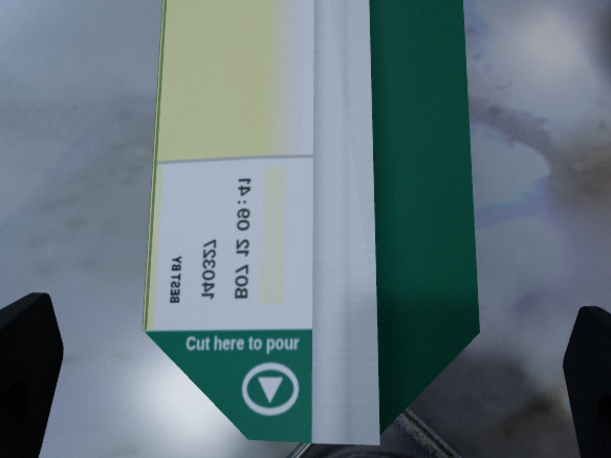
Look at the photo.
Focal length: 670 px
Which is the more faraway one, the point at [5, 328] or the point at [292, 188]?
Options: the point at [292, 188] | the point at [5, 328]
the point at [292, 188]
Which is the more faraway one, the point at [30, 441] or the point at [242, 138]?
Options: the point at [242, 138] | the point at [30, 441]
the point at [242, 138]
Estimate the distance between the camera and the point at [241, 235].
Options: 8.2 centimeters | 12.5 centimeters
12.5 centimeters
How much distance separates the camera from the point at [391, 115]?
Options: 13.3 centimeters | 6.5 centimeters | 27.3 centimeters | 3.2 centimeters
13.3 centimeters
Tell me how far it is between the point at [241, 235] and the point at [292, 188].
1.3 centimeters
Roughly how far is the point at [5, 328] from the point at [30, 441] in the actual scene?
2.2 centimeters
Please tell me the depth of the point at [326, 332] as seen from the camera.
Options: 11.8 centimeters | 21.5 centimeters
11.8 centimeters
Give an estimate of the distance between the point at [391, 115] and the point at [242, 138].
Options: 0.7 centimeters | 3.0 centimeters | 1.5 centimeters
3.0 centimeters
